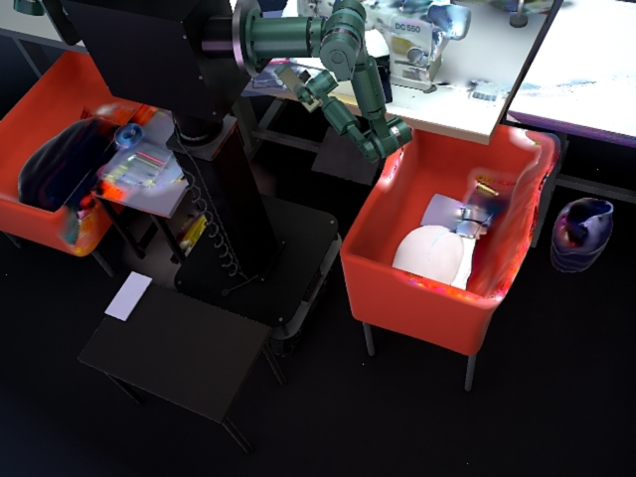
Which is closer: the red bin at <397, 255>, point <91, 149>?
The red bin at <397, 255>
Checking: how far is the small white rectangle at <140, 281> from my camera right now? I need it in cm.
214 cm
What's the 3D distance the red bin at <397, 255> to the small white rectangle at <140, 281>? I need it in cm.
87 cm
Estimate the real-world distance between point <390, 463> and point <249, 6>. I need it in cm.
153 cm
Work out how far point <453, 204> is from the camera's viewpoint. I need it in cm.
205 cm
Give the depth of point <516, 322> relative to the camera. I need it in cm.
235 cm
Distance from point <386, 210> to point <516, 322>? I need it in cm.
78 cm
